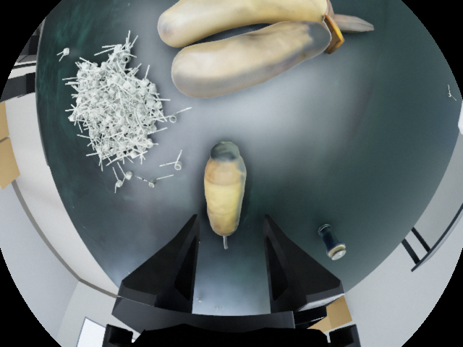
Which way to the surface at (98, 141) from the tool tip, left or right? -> Left
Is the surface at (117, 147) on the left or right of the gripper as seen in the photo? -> Left
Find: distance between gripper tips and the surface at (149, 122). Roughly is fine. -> Roughly 9 cm
